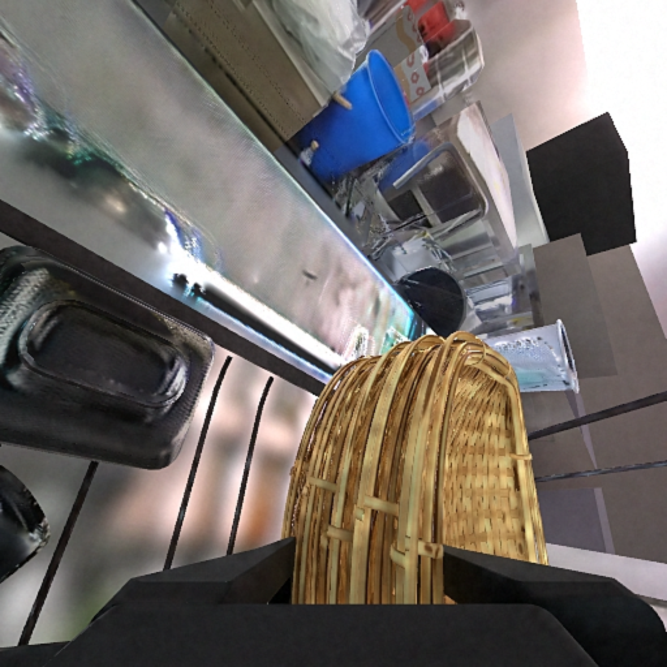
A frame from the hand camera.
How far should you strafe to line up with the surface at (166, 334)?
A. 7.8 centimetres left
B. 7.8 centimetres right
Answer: A
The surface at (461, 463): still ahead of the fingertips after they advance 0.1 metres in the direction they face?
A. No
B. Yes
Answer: A
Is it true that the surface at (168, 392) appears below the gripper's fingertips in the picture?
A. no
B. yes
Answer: A
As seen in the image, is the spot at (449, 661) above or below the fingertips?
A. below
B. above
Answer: A
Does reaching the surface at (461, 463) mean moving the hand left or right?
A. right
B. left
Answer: A
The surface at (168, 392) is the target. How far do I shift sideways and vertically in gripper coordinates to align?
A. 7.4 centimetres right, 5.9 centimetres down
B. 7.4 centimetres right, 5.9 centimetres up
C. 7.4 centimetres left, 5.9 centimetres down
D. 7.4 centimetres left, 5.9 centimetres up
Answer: D
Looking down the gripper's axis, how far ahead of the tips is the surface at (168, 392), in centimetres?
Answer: 0.8 centimetres
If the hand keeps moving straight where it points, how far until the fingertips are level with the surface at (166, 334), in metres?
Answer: 0.009 metres
